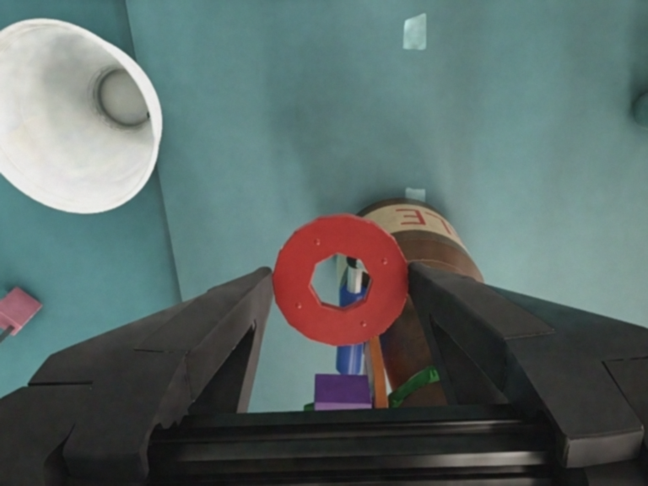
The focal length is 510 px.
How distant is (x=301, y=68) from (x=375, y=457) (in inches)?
9.38

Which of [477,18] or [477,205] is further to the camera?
[477,205]

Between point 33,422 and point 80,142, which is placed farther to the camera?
point 80,142

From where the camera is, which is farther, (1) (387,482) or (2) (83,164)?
(2) (83,164)

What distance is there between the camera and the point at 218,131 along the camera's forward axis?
29.4 centimetres

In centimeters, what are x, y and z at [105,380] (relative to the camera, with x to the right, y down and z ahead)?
(-3.6, 2.3, 8.5)

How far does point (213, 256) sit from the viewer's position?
0.326m

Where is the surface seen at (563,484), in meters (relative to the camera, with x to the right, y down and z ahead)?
(0.039, 0.039, 0.083)

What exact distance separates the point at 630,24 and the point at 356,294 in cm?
20.8

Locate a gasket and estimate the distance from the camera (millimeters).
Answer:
(390, 280), 162 millimeters

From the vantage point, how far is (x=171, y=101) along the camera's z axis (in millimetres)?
287

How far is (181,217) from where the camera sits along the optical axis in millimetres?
315

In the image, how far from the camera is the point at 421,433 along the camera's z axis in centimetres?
8.8

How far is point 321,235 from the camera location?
158mm

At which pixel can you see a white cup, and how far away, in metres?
(48,72), 0.247 metres

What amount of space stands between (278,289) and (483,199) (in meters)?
0.190

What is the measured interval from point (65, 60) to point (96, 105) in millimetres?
37

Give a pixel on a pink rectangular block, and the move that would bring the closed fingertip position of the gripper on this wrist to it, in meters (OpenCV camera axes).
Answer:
[13,320], offset (-0.195, 0.039, 0.149)

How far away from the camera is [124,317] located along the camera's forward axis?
0.344m

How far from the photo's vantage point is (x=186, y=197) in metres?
0.310
